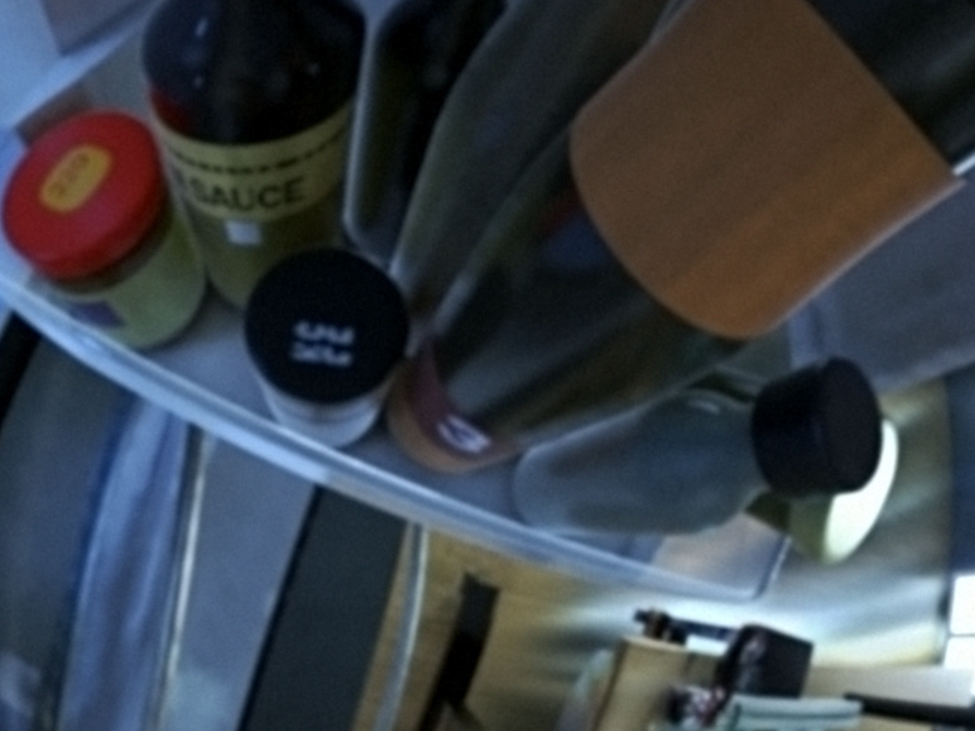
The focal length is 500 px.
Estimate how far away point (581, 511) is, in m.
0.16
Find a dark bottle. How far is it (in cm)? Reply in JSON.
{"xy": [276, 143], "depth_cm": 11.7}
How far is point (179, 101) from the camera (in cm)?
9.8
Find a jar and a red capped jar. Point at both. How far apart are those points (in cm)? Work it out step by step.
Jar: pixel (299, 339), depth: about 13.2 cm
Red capped jar: pixel (78, 236), depth: about 12.2 cm
Gap across the image: about 8.0 cm
Depth gap = 13.2 - 12.2 = 1.0 cm
Straight-line distance = sqrt(gap across the image^2 + depth gap^2) = sqrt(8.0^2 + 1.0^2) = 8.1 cm
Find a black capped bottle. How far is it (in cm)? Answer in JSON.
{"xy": [839, 422], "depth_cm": 7.9}
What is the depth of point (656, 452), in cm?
12.3
